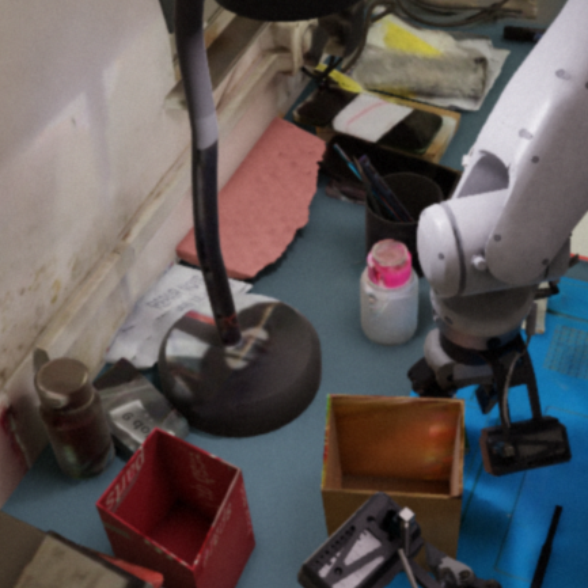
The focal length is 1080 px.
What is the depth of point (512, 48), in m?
1.486
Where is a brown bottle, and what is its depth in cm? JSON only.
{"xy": [79, 440], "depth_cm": 101.6}
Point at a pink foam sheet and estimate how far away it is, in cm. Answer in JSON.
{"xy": [257, 236], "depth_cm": 123.9}
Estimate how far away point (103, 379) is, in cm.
112.6
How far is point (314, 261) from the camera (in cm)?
124.1
